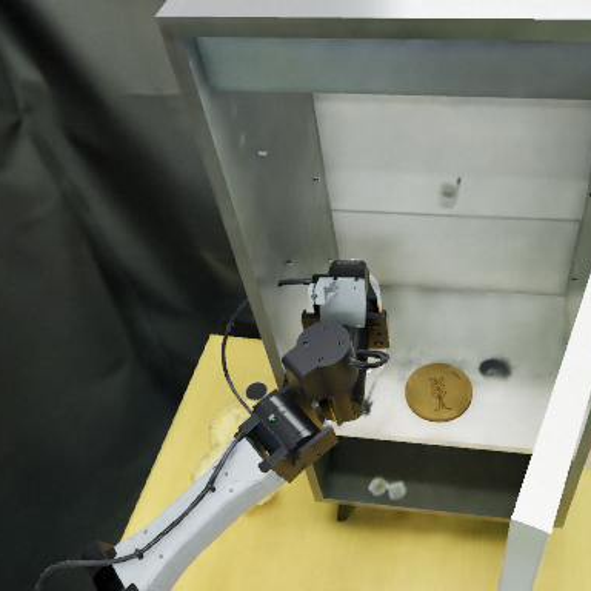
How far should the jaws open to grab the brown coaster in mm? Digits only. 97
